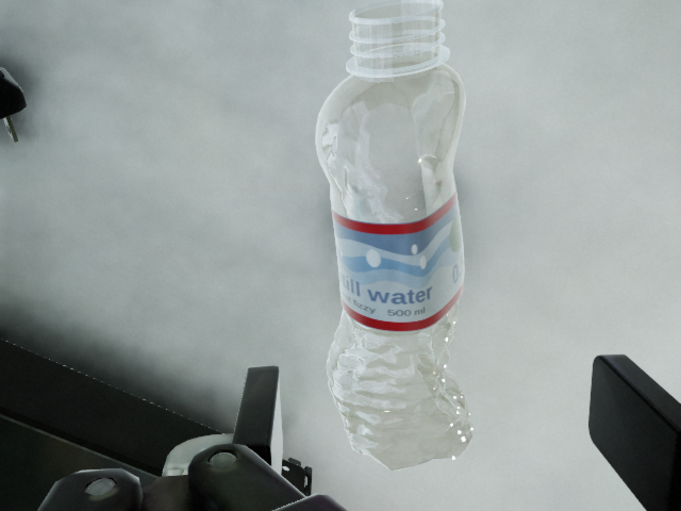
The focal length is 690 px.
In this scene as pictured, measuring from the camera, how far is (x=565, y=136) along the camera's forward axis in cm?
25.1

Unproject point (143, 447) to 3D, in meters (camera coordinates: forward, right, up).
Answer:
(0.246, -0.071, -0.069)

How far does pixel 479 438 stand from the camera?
318mm

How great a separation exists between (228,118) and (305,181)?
1.41 inches

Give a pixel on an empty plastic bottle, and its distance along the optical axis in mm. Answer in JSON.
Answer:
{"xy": [383, 368], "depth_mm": 227}

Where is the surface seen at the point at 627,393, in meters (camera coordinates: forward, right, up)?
(0.143, 0.060, -0.029)

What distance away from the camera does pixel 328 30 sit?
228mm

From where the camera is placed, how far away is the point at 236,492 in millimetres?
102

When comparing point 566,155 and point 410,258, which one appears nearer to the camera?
point 410,258

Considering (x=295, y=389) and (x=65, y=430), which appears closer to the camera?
(x=65, y=430)

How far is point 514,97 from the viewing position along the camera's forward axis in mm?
243

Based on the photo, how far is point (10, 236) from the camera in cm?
25.5

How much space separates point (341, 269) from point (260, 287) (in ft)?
0.189

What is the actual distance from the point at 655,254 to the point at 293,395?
0.162m

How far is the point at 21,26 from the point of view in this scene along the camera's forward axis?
22.0 centimetres

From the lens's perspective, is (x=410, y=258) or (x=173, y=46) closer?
(x=410, y=258)

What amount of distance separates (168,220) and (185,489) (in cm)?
15.5

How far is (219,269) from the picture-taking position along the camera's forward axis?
26.7 cm
